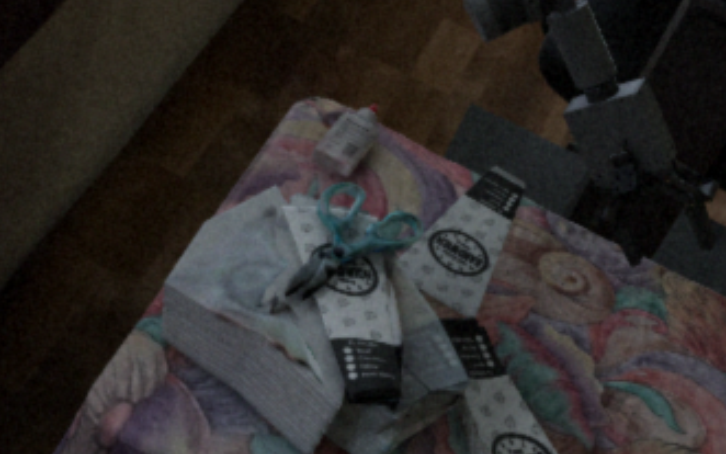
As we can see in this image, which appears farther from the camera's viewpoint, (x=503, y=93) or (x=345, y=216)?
(x=503, y=93)

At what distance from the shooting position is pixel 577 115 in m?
1.65

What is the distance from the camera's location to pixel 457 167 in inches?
80.12

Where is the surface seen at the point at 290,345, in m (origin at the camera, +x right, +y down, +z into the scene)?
(-0.074, 0.121, 1.571)

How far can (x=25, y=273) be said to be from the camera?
2685mm

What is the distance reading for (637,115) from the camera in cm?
162.4

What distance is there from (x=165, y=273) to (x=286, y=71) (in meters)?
0.70

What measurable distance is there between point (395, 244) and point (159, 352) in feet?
0.94

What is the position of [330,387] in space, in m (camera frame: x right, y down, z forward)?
(-0.033, 0.161, 1.548)

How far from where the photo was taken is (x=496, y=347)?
1.81 metres

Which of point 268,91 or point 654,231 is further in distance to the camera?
point 268,91

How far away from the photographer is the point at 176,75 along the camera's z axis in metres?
3.16

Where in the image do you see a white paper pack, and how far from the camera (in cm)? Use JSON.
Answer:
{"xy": [479, 237], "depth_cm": 194.1}

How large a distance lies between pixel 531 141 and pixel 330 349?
3.951ft

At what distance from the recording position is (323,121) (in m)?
2.01

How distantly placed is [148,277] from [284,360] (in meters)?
1.24

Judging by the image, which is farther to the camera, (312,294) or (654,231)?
(654,231)

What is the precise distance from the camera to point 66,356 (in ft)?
8.48
